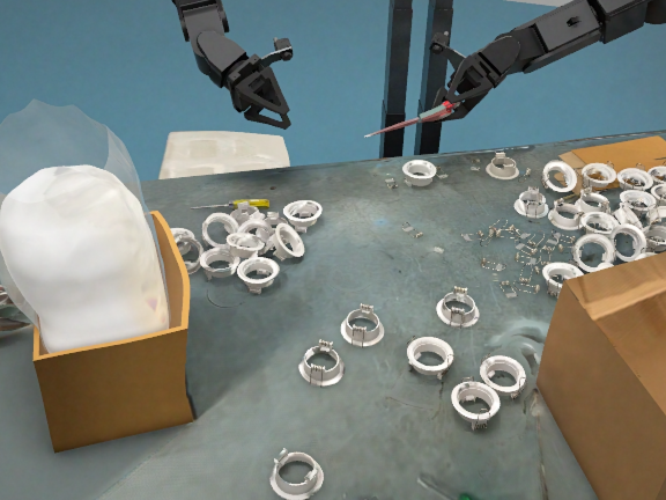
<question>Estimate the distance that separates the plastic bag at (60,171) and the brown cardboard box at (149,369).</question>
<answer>25.5cm.</answer>
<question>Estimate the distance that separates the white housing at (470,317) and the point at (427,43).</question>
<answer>95.6cm.</answer>
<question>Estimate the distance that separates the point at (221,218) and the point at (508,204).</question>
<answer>50.2cm.</answer>
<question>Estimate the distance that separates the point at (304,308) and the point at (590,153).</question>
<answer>70.6cm.</answer>
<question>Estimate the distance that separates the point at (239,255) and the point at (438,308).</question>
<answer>31.1cm.</answer>
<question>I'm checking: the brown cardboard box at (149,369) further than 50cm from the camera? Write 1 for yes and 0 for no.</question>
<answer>1</answer>
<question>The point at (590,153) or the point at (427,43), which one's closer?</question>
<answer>The point at (590,153).</answer>
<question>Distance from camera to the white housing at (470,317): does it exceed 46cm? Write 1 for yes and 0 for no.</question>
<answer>1</answer>
